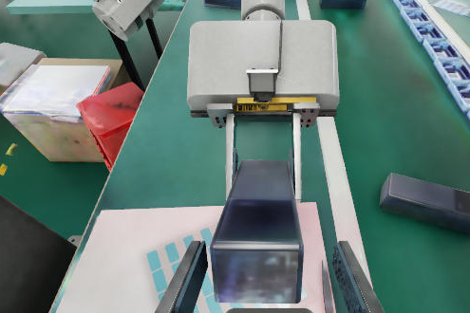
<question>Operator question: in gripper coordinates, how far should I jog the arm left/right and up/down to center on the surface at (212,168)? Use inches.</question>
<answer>To line the gripper up with the surface at (212,168) in its own frame, it should move 4.4 in to the left and 2.3 in down.</answer>
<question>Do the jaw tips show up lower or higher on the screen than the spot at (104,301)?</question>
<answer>The jaw tips are higher in the camera image.</answer>
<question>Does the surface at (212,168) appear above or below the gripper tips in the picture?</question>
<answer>The surface at (212,168) appears above the gripper tips in the picture.</answer>
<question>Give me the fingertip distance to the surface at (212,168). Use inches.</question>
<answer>The Euclidean distance from the gripper fingertips to the surface at (212,168) is 14.6 in.</answer>
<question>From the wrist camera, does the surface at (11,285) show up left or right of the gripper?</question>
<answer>With the gripper as reference, the surface at (11,285) sits to the left.</answer>
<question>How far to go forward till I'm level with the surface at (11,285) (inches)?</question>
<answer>The along-axis distance from the fingertips to the surface at (11,285) works out to 5.3 in.</answer>
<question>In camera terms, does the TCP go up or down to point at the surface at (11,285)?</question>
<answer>For the fingers to point right at the surface at (11,285), the wrist-cam view says move down.</answer>
